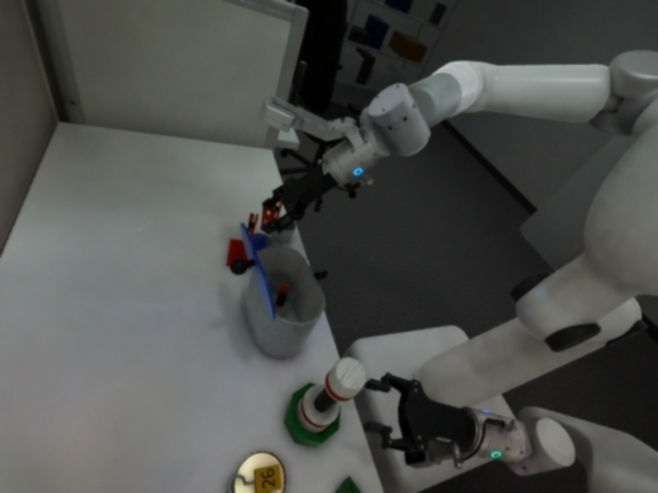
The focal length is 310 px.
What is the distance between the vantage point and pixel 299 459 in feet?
1.420

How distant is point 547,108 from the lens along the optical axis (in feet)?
2.001

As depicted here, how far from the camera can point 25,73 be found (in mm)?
583

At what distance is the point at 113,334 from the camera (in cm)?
46.2

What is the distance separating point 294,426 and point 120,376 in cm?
24.8

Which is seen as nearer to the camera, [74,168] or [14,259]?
[14,259]

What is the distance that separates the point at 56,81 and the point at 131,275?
51.2cm

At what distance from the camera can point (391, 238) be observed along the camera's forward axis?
6.845 ft

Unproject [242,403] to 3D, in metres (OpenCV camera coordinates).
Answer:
(-0.126, 0.228, 0.456)

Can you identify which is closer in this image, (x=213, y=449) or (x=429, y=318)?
(x=213, y=449)

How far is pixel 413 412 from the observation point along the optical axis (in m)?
0.421

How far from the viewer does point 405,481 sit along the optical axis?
895mm

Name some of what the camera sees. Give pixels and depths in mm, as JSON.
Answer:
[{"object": "red-banded cylinder", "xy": [326, 400], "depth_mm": 397}, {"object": "golden round lid", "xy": [254, 461], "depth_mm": 414}, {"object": "can", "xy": [292, 335], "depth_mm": 460}, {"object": "yellow tag", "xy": [272, 476], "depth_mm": 403}]

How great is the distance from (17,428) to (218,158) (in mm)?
648

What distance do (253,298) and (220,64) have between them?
574 millimetres

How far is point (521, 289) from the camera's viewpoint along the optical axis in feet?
2.361

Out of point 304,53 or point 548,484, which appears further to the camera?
point 304,53

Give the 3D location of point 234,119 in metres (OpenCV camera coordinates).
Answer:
(-0.253, -0.342, 0.844)
